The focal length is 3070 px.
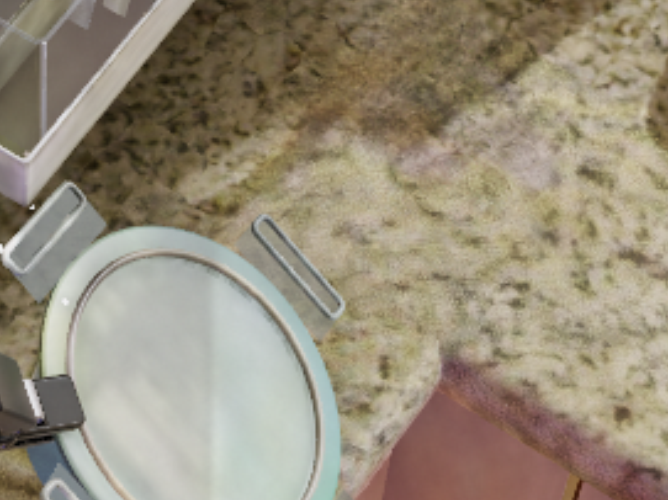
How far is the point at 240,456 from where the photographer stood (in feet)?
4.075

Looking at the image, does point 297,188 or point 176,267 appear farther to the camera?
point 297,188

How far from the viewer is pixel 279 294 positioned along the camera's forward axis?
1288mm

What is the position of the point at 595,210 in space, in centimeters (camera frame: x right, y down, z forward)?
(12.1, -1.8, 142.8)

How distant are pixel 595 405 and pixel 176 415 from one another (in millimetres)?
233

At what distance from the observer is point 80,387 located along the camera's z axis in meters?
1.201

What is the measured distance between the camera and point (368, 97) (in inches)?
57.14

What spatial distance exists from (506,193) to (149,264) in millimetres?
240

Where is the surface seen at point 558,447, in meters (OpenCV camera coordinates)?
(0.100, 0.088, 1.377)

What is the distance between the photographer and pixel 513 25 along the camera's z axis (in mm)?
1478

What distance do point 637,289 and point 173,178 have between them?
0.219 metres

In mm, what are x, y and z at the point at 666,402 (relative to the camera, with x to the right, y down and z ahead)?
(149, 68, 1379)

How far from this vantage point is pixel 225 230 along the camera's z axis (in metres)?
1.409

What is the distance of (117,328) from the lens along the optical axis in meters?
1.225

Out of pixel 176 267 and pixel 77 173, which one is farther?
pixel 77 173

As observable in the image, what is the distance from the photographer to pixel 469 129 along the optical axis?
144.6 centimetres

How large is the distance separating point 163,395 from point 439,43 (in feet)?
1.022

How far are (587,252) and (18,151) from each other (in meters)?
0.267

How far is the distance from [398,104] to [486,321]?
0.400 feet

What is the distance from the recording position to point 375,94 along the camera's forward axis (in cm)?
145.2
